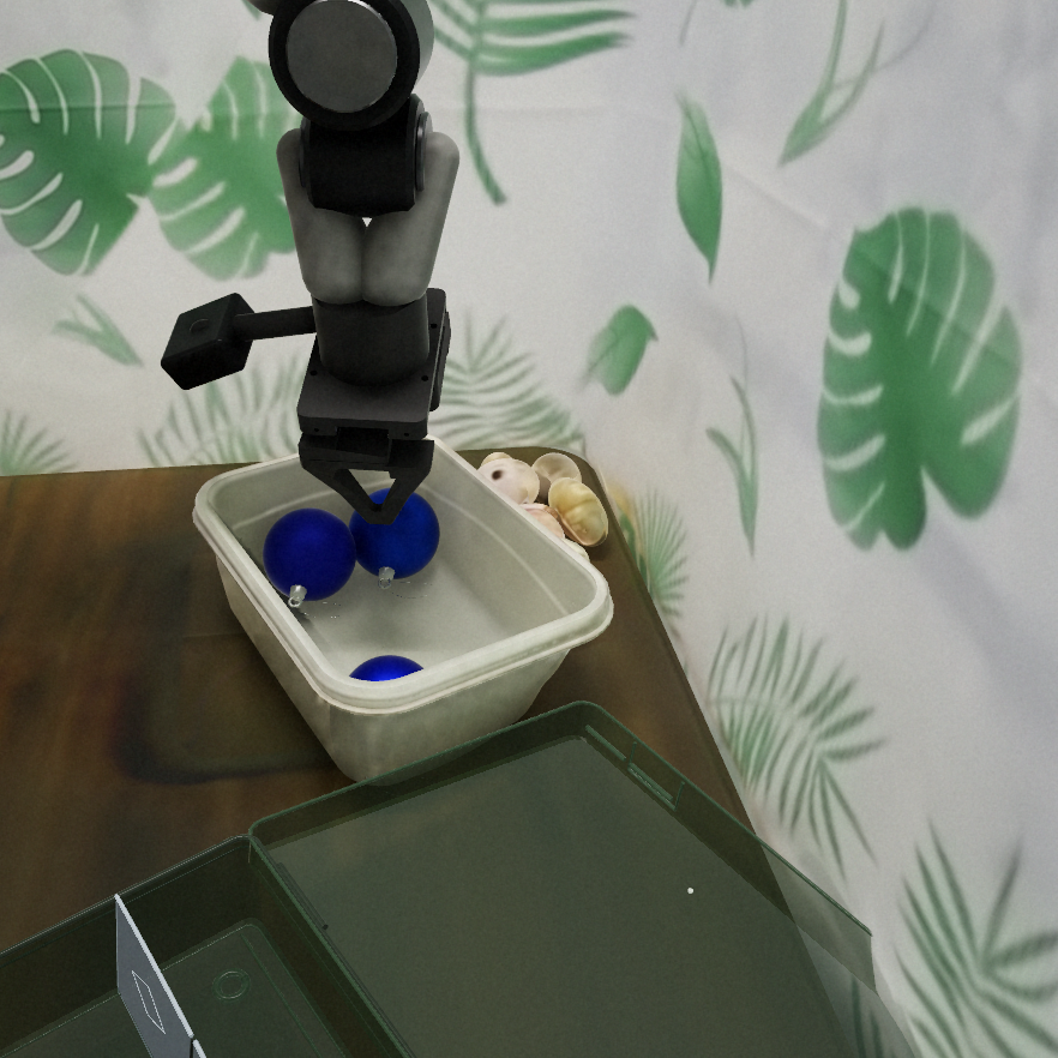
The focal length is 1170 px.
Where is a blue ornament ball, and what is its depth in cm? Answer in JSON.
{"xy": [299, 565], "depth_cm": 66.6}
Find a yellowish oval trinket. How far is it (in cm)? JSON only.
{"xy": [577, 499], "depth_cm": 74.1}
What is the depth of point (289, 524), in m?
0.675
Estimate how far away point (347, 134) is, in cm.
52.6
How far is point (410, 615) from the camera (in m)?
0.686
